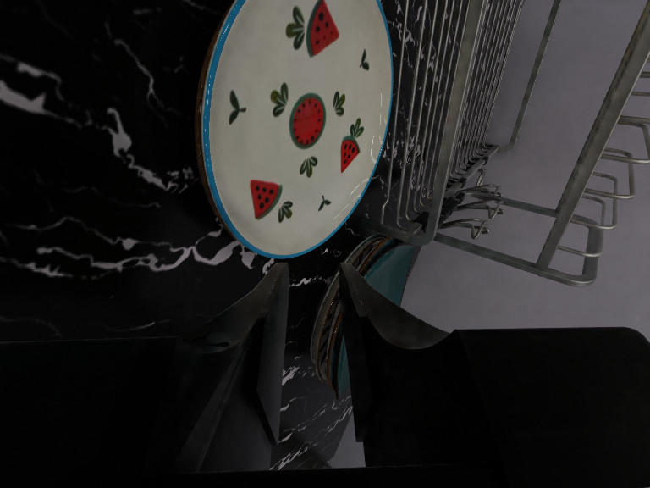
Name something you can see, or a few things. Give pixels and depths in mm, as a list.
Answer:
- white watermelon plate (281,129): 225 mm
- silver metal dish rack (444,188): 325 mm

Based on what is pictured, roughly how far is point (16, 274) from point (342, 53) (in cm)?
24.3

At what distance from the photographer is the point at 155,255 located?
0.202m

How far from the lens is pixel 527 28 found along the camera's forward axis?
69.6 centimetres

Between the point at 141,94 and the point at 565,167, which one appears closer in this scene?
the point at 141,94

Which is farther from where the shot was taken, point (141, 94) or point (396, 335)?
point (141, 94)

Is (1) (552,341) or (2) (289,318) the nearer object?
(1) (552,341)

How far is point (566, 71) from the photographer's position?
2.119 feet

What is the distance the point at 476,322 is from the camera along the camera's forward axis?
63.9cm

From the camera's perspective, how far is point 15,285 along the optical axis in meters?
0.150

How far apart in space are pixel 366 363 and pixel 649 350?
55mm

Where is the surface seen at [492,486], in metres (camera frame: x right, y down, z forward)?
(0.013, 0.019, 0.025)

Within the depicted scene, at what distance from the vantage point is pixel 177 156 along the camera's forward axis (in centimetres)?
19.2

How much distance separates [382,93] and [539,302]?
51.8cm

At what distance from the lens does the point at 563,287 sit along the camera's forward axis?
58.5cm

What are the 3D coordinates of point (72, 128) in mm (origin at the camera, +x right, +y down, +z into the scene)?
(-116, -53, 148)

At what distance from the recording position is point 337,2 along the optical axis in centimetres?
21.9

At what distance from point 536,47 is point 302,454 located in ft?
3.016
